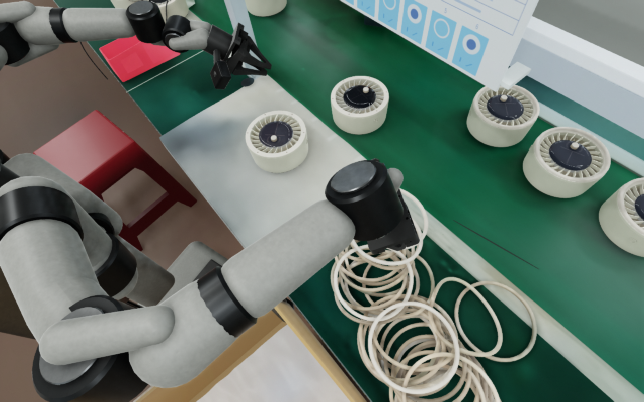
Determine whether pixel (118, 45) or the off-white coil near (426, 225) is closer to the camera.
Answer: the off-white coil near (426, 225)
Which object lies further away from the lens, pixel (255, 120) or the red stool near (95, 150)?
Answer: the red stool near (95, 150)
What distance separates pixel (158, 372) from the camera (meters)? A rough figure will do.
Answer: about 0.28 meters
whats closer to the camera pixel (226, 318) or pixel (251, 242)
Answer: pixel (226, 318)
Is it more than 0.6 meters from the camera to pixel (271, 10)?
Answer: yep
